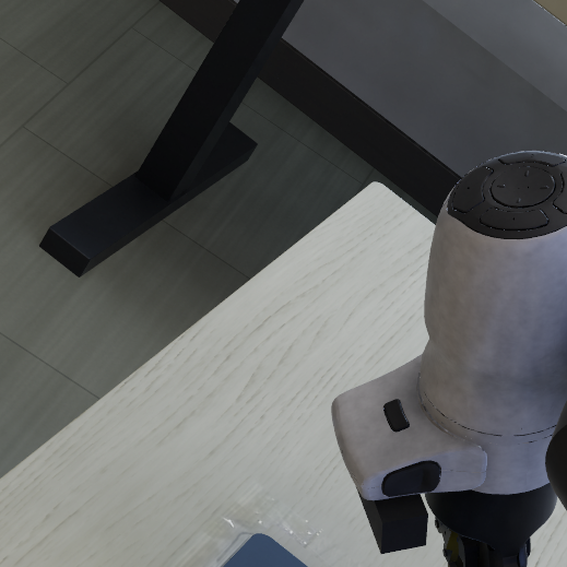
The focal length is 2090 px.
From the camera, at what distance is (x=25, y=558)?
122.6cm

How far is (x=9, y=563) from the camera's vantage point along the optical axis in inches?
47.89

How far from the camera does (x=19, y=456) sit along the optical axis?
2.477 m

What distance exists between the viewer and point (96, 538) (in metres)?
1.271

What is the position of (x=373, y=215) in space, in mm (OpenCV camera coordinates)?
(75, -56, 1749)

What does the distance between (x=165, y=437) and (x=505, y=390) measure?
1.257 feet

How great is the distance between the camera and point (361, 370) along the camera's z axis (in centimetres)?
156.0

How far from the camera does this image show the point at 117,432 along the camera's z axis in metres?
1.359

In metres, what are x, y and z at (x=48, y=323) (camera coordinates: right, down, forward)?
(-0.300, 0.052, 2.702)

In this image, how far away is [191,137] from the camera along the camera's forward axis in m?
2.948

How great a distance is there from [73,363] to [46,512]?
1.406 m

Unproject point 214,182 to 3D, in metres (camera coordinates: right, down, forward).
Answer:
(-0.103, -0.151, 3.172)

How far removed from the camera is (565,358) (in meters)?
1.041

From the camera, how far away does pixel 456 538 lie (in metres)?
1.205
